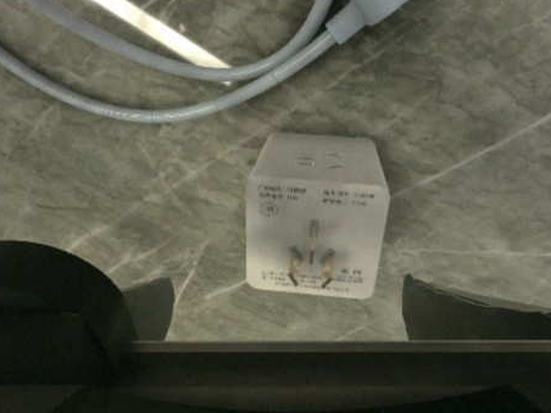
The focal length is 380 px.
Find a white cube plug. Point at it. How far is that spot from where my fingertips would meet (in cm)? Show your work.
Where the fingertips would meet: pixel (287, 265), depth ≈ 13.3 cm
White cube plug: pixel (333, 239), depth ≈ 16.6 cm
Ahead = object depth − fingertip depth = 16.6 − 13.3 = 3.3 cm
Right of the fingertips ≈ 1.9 cm
Down from the fingertips ≈ -0.3 cm
Distance = √(ahead² + right² + down²) = √(3.3² + 1.9² + (-0.3)²) = 3.8 cm
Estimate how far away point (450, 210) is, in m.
0.220
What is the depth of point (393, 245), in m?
0.233
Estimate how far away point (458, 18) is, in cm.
17.8
